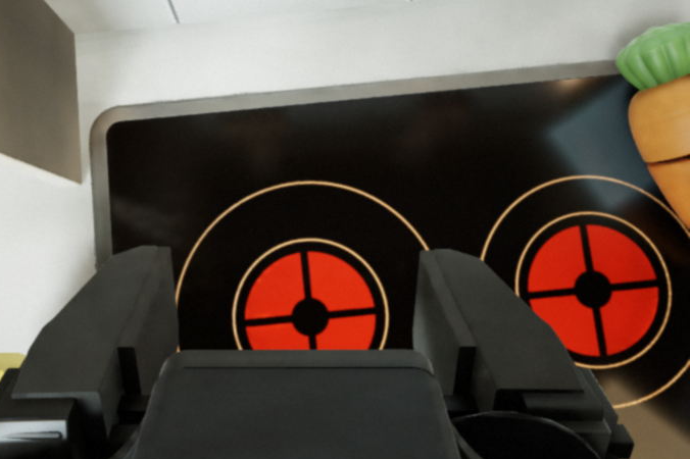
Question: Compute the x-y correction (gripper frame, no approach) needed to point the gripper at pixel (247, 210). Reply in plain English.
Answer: You'd move 20 mm left and 38 mm down.

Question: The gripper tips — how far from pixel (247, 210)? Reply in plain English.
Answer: About 117 mm from pixel (247, 210).

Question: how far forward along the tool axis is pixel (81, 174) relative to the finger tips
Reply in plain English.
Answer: Looks like 119 mm.

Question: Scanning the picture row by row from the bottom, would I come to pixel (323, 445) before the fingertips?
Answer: Yes.

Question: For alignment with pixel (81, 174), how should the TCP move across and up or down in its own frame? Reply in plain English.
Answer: It's 88 mm left and 26 mm down.

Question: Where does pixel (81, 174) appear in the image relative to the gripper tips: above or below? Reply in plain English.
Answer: Pixel (81, 174) appears above the gripper tips in the image.

